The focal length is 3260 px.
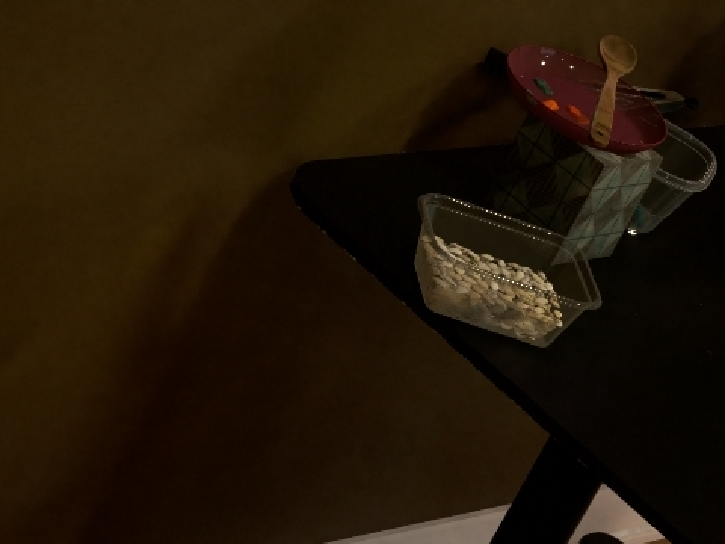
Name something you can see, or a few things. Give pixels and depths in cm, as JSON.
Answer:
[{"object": "wooden spoon", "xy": [615, 52], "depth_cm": 358.2}]

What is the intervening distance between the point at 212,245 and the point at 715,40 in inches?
30.82

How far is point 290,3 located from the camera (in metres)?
3.204

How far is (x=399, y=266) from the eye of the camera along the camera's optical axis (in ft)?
10.721

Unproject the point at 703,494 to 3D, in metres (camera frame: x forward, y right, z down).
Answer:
(3.135, 0.327, 0.214)

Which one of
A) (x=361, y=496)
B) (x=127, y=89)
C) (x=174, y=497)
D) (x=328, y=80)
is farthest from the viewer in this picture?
(x=361, y=496)

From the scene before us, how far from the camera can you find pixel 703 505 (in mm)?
3116

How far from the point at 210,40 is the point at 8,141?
0.793ft

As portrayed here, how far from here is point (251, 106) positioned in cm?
326.8

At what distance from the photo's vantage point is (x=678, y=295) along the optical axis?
3.504 m

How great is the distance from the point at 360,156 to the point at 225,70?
29.5cm

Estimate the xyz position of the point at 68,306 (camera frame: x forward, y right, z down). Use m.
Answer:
(3.265, -0.294, 0.034)

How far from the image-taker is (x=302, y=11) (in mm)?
3226

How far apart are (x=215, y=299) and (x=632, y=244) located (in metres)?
0.469

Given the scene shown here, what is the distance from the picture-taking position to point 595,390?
126.93 inches

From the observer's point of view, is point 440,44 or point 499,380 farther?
point 440,44

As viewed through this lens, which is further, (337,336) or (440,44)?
(337,336)

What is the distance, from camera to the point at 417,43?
11.179ft
